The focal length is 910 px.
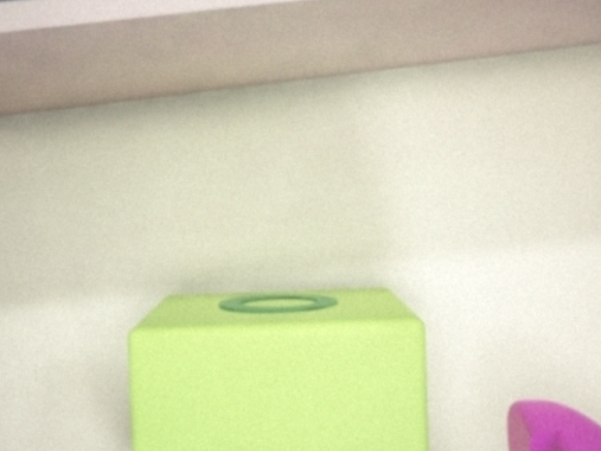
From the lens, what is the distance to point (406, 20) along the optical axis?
0.287 ft

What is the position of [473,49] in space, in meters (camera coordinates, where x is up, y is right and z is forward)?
(0.022, 0.022, 0.113)

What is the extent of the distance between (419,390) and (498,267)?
0.035 m

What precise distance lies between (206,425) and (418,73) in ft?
0.185

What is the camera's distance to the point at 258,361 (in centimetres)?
9.4

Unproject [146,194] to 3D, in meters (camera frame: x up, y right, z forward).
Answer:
(0.004, -0.021, 0.122)

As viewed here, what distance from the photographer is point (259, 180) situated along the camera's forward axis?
12.3cm

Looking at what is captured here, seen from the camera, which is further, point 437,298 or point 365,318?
point 437,298

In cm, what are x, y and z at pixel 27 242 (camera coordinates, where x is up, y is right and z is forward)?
(-0.2, -3.7, 12.2)

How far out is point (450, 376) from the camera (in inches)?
4.90

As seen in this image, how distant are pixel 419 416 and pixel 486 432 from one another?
0.113 feet

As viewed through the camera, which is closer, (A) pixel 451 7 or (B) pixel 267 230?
(A) pixel 451 7

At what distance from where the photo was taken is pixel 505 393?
125 mm

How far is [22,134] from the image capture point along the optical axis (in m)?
0.122

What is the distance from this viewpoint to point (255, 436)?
0.309ft

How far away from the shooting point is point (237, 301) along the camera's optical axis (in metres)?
0.109

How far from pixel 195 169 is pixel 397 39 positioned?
0.037 meters

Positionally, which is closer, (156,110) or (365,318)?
(365,318)

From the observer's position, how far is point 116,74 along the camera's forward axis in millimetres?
98
